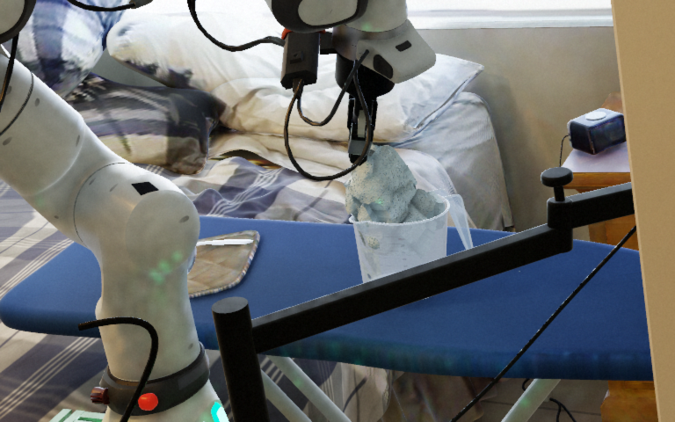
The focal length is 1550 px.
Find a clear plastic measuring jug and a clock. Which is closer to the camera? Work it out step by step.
Clear plastic measuring jug: at (395, 237), depth ~ 196.0 cm
Clock: at (592, 139), depth ~ 303.5 cm
Comparison: 196.0 < 303.5
Answer: clear plastic measuring jug
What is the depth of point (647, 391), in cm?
319.0
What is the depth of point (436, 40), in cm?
363.5
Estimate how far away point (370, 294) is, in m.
1.489
